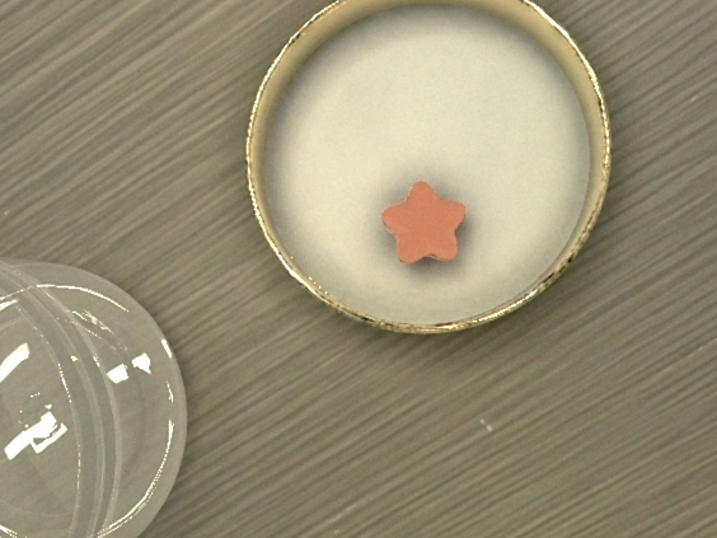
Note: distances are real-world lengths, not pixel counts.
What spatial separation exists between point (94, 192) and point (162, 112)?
0.03m

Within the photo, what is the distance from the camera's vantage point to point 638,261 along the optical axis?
0.15 m

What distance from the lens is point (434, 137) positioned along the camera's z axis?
0.15 metres

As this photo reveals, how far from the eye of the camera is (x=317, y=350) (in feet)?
0.50

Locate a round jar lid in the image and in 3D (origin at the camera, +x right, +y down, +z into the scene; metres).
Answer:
[380, 117], at (0.006, -0.038, 0.152)

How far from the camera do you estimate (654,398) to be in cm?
14.3

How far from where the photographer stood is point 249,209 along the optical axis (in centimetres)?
15.7

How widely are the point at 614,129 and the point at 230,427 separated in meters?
0.12

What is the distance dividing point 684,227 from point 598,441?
57mm

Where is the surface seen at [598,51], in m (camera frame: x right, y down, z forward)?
(0.060, -0.054, 0.150)

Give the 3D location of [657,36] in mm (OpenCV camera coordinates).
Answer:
(74, -57, 149)

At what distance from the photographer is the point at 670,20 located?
0.488 feet

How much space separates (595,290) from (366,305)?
57mm

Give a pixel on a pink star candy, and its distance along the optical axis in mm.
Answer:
(425, 209), 143 mm

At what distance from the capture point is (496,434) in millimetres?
147

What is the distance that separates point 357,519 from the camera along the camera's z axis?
149 millimetres
